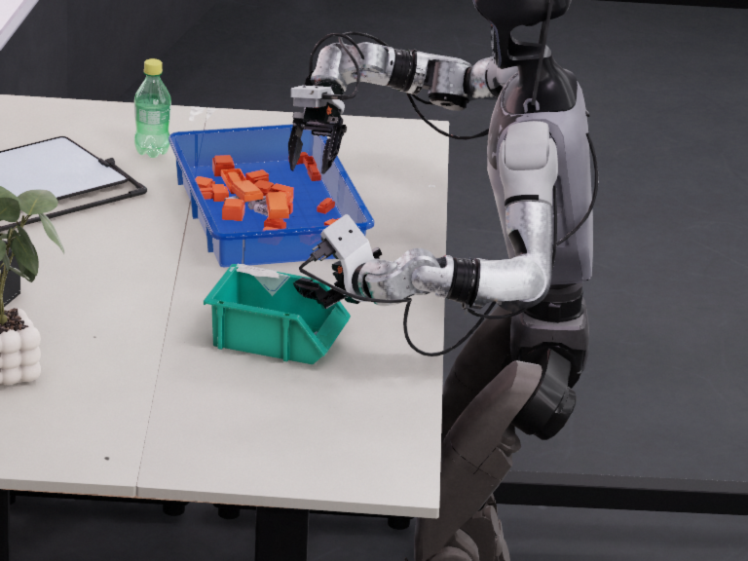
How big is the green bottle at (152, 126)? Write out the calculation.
Actual size ≈ 13.7 cm
Opposite edges: (152, 75), (152, 157)
Size in the image = 157 - 75 = 82 px
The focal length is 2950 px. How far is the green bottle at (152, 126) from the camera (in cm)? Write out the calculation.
Depth = focal length × actual size / size in the image = 2950 × 13.7 / 82 = 492.9 cm
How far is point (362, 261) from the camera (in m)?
4.110
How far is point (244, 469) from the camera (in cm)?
390.6
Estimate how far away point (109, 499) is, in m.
5.222
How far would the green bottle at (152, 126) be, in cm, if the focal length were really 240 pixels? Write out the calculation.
Depth = focal length × actual size / size in the image = 240 × 13.7 / 82 = 40.1 cm
